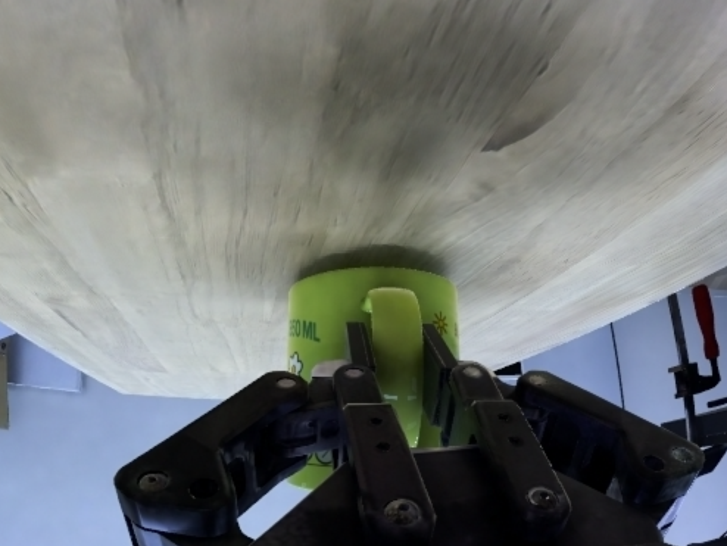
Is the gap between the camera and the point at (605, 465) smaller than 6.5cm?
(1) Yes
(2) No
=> (2)
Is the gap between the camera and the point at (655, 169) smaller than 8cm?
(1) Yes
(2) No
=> (2)
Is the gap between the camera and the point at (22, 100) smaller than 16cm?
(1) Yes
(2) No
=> (1)
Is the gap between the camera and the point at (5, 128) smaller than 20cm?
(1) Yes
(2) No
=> (1)
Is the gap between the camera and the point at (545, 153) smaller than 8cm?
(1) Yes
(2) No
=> (2)
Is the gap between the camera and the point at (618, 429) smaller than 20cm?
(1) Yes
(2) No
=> (1)
